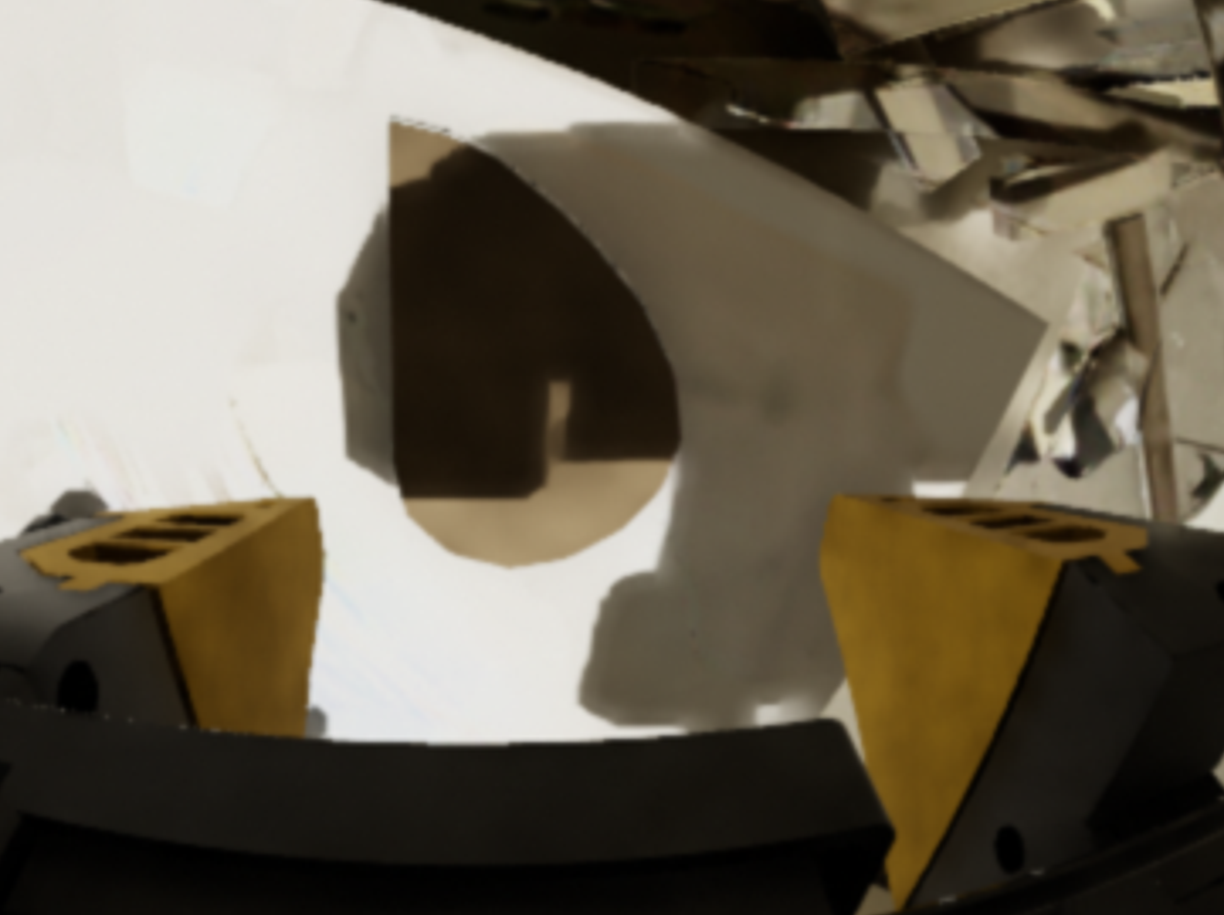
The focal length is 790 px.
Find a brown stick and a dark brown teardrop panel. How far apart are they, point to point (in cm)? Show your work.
Brown stick: pixel (1157, 449), depth ≈ 45.6 cm
Dark brown teardrop panel: pixel (523, 425), depth ≈ 15.4 cm
Offset across the image ≈ 49.1 cm
Depth offset = 45.6 − 15.4 = 30.2 cm
Straight-line distance = √(offset across the image² + depth offset²) = √(49.1² + 30.2²) = 57.6 cm
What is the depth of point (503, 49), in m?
0.136
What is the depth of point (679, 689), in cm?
17.9
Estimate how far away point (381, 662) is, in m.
0.176
